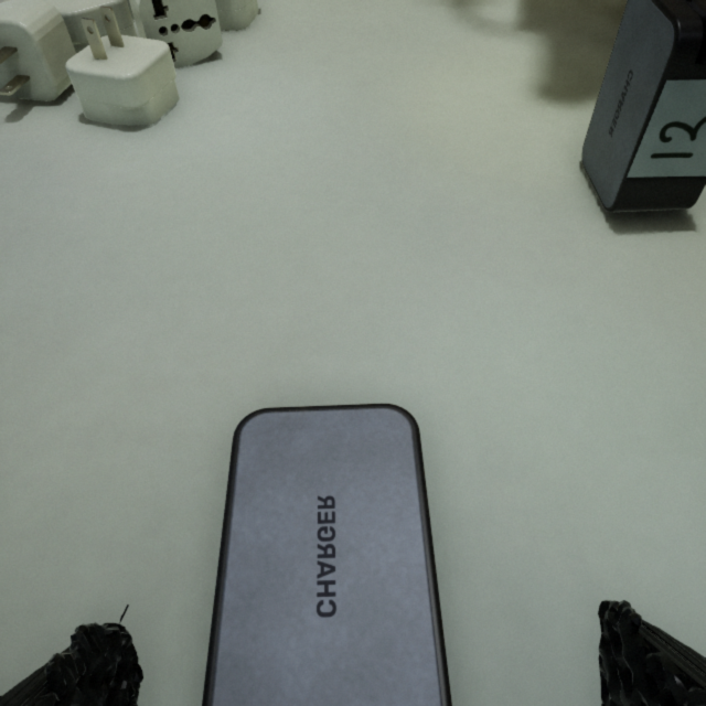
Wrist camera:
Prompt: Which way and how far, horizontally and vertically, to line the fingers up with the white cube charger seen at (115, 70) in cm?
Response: Left: 9.9 centimeters, up: 10.2 centimeters

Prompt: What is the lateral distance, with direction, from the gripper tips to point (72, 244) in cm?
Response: Left: 10.1 centimeters

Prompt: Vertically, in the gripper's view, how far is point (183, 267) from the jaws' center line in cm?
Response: Up: 3.3 centimeters

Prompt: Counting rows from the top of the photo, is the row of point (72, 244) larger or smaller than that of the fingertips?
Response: Smaller

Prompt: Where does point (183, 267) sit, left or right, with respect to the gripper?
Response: Left

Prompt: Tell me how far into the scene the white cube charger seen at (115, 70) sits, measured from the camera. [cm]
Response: 24.8 centimeters

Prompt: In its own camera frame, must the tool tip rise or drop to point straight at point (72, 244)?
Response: Up

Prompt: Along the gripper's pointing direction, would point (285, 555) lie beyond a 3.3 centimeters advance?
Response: Nope

